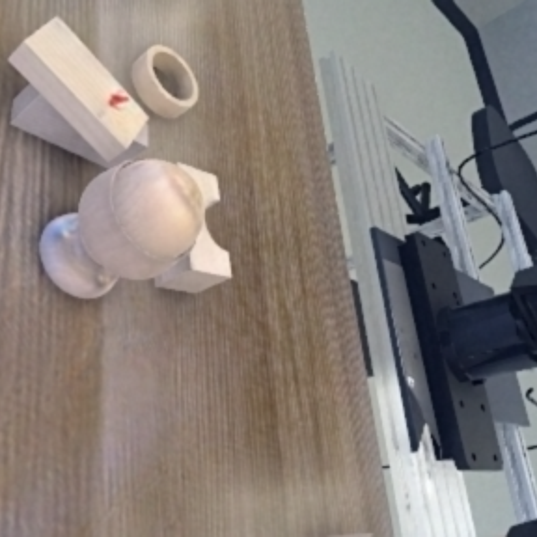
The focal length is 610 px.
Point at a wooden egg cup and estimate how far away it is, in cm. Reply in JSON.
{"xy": [107, 252], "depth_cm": 24.4}
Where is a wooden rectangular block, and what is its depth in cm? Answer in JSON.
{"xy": [112, 122], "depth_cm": 27.4}
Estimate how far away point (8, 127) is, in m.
0.287
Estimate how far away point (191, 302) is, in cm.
33.7
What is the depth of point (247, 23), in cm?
49.6
